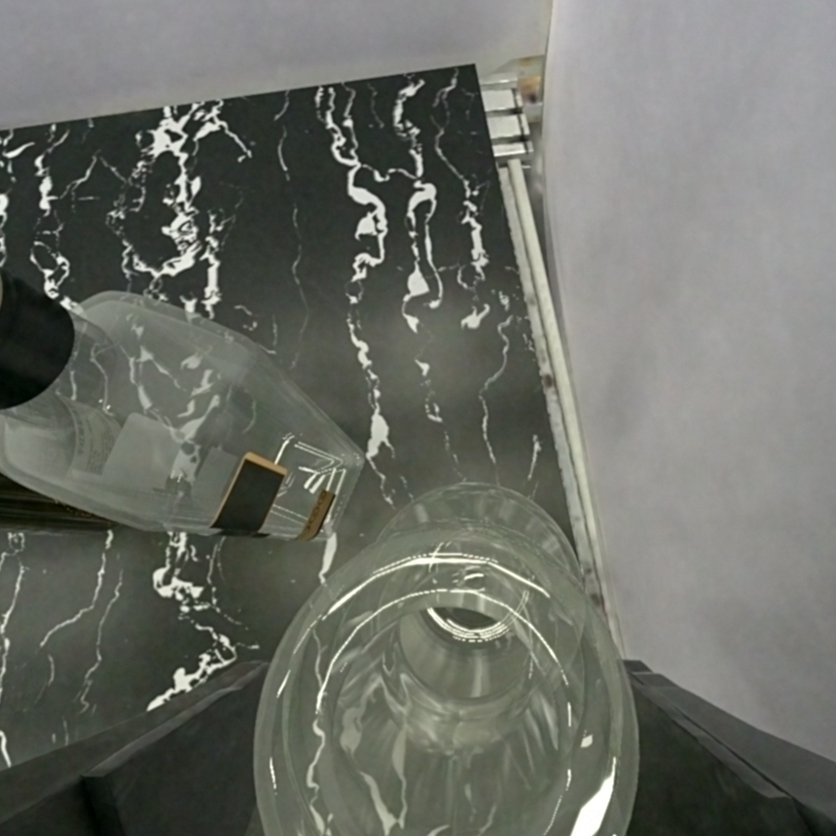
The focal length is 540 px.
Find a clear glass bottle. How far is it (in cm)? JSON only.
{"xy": [495, 752], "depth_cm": 5.9}
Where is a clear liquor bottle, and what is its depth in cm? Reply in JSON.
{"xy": [224, 464], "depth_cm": 17.3}
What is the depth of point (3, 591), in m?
0.326
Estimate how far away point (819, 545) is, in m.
0.097
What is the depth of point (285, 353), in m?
0.374
